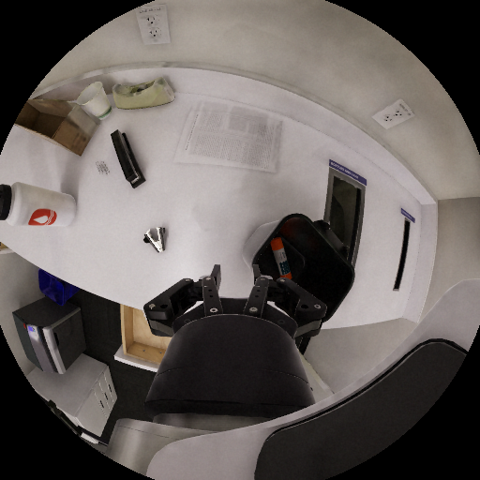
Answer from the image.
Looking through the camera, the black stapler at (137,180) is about 34.4 cm away.
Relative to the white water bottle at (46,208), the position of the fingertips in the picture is lower.
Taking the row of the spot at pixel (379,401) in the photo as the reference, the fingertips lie above it.
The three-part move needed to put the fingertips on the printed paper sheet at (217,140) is 5.2 cm left, 23.6 cm up and 22.9 cm forward.
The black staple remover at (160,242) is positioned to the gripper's left.
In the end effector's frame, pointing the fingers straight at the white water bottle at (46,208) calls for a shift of 41.8 cm left and 10.5 cm up.
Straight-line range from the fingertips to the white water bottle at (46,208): 43.2 cm.
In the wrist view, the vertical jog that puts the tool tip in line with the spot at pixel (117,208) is 8.0 cm up.
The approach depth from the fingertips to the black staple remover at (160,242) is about 15.1 cm.
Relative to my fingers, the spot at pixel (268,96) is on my right.
